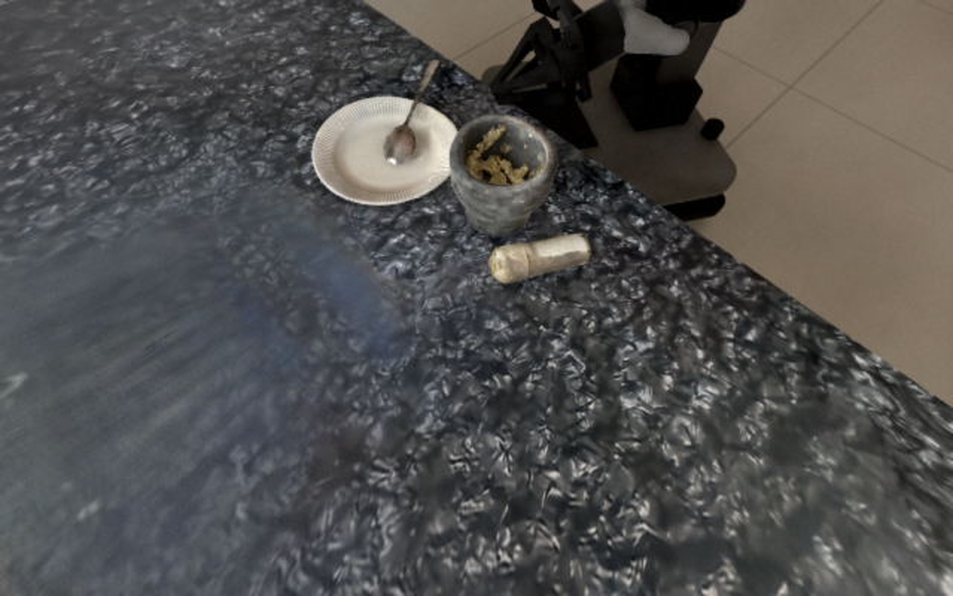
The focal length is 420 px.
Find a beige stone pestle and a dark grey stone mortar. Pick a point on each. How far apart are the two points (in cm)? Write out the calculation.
Beige stone pestle: at (520, 254), depth ≈ 42.9 cm
Dark grey stone mortar: at (505, 134), depth ≈ 45.1 cm
Offset across the image ≈ 13.0 cm
Depth offset = 45.1 - 42.9 = 2.2 cm
Total distance = √(offset across the image² + depth offset²) = √(13.0² + 2.2²) = 13.2 cm
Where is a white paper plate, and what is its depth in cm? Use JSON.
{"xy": [343, 149], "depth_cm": 53.9}
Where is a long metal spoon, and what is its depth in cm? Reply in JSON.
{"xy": [395, 140], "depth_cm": 52.6}
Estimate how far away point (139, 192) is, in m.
0.51
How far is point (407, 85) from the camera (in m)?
0.60
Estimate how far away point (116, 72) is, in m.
0.60
